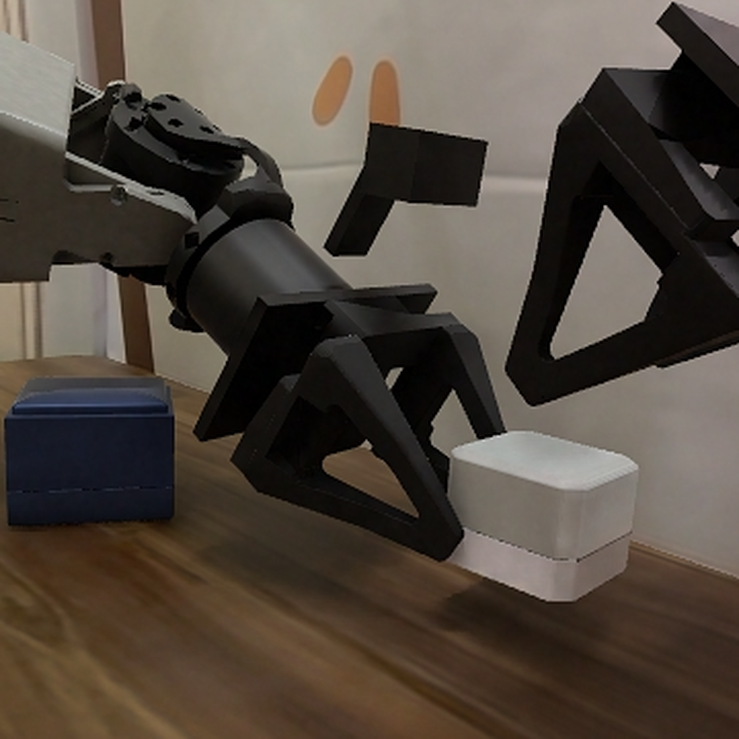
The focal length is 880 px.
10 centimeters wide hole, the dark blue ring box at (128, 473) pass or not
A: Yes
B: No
A
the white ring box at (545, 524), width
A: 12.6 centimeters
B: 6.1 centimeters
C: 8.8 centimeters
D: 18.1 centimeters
B
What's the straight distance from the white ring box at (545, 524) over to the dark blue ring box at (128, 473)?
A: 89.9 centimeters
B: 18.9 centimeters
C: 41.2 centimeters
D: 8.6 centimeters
B
